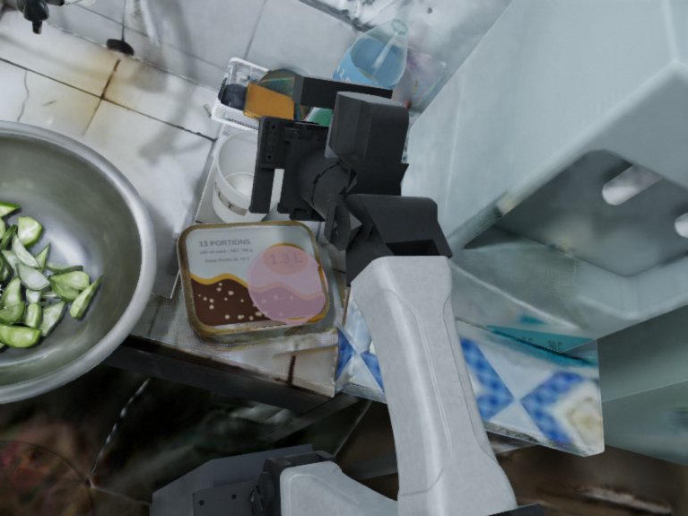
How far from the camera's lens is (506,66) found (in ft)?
2.269

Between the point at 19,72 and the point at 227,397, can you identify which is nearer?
the point at 19,72

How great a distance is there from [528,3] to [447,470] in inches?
22.68

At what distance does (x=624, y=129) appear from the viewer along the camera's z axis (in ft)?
1.573

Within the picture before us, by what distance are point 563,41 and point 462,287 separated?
32.2cm

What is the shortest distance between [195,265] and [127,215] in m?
0.107

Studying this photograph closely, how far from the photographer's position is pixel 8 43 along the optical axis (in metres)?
0.934

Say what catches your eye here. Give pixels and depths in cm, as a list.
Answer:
- pink disc [274,283]: 79.8 cm
- ice cream tub [220,265]: 78.0 cm
- vegetable slice [30,281]: 71.5 cm

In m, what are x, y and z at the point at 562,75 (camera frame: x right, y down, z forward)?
(0.214, -0.178, 0.561)

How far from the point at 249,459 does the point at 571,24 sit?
64.0cm

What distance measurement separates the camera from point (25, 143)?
28.44 inches

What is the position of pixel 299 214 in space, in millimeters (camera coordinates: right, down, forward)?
(-47, -46, 601)

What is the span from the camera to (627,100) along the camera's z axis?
45.8cm

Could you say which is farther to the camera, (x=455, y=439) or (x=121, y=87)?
(x=121, y=87)

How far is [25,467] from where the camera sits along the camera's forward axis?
1.338m

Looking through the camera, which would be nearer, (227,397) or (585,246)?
(585,246)

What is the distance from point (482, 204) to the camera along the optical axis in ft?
2.066

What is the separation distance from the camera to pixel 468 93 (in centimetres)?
77.6
